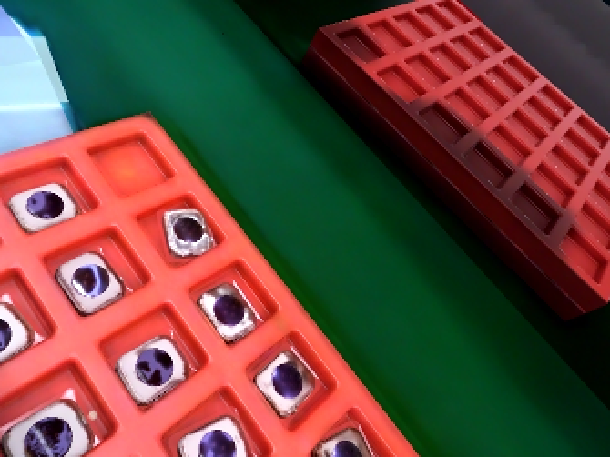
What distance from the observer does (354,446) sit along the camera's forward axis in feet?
1.10

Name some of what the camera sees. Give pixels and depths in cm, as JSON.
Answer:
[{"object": "watch", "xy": [146, 381], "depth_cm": 29.3}, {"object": "translucent sheet", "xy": [13, 77], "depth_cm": 39.9}]

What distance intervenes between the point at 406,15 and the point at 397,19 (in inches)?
1.04

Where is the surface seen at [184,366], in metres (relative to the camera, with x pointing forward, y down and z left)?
(0.310, 0.097, 0.085)

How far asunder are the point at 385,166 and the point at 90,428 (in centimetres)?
43.8

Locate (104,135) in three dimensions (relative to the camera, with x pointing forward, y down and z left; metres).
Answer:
(0.382, -0.081, 0.176)

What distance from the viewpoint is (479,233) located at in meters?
0.58

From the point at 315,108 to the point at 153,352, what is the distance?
38.6 centimetres

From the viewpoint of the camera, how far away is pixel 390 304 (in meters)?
0.46

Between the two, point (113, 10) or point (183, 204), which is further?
point (113, 10)

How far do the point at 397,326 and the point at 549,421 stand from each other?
17.9cm

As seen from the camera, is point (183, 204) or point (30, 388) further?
point (183, 204)

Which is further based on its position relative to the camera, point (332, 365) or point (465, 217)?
point (465, 217)

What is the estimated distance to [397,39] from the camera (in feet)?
2.24

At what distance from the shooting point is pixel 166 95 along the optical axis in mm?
480

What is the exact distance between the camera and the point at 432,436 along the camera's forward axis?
39.9 centimetres

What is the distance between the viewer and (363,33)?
631 millimetres

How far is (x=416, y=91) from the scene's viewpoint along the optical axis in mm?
622
